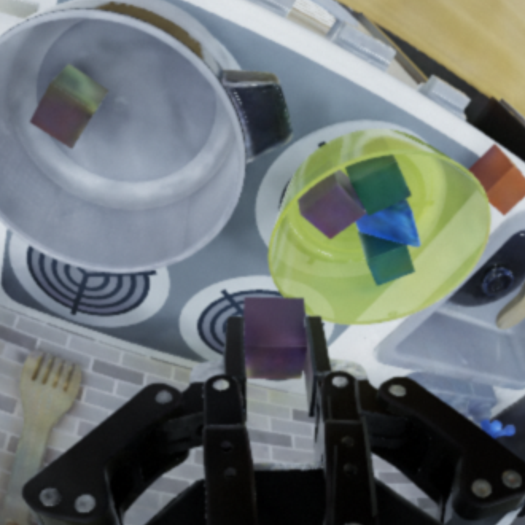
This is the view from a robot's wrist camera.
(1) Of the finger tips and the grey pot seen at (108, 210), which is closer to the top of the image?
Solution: the grey pot seen at (108, 210)
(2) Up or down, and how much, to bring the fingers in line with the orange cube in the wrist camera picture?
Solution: up: 5.0 centimeters
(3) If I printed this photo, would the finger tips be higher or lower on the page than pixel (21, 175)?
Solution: lower
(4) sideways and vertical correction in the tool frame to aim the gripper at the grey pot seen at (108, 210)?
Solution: left: 8.8 centimeters, up: 2.8 centimeters
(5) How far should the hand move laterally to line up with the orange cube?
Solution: right: 13.2 centimeters
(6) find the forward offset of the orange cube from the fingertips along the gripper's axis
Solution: around 6.2 centimeters
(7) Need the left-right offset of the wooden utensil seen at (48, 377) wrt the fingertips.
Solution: left: 15.7 centimeters
